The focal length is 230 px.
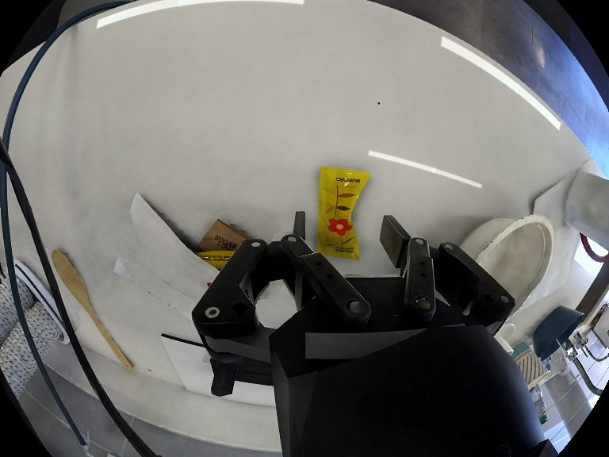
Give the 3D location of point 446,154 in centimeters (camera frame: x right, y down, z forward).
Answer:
(11.8, -6.2, 16.4)

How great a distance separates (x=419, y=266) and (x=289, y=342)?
0.210ft

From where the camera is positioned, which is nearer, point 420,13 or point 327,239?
point 327,239

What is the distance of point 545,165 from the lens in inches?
6.30

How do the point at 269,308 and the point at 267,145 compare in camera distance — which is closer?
the point at 267,145

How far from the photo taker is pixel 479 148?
159 millimetres

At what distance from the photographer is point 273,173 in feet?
0.56

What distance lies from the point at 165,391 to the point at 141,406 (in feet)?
0.21

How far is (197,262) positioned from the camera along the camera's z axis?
18.3 centimetres

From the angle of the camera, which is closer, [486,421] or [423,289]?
[486,421]

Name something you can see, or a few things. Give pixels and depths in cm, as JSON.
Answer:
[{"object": "yellow packet", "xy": [342, 240], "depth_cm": 18.5}, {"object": "white napkin", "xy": [150, 225], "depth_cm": 18.2}, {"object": "wooden spoon", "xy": [59, 265], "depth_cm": 21.1}, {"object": "blue bowl", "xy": [545, 331], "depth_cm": 28.5}]

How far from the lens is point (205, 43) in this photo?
123 millimetres

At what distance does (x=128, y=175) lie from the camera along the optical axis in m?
0.17

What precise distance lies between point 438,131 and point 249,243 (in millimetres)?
164

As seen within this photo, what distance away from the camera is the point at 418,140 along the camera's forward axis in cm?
15.9

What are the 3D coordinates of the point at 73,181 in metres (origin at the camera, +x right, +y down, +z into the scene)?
(-0.253, -0.052, 0.164)

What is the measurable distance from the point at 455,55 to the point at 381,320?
201mm

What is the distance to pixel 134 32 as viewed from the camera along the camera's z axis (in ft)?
0.35
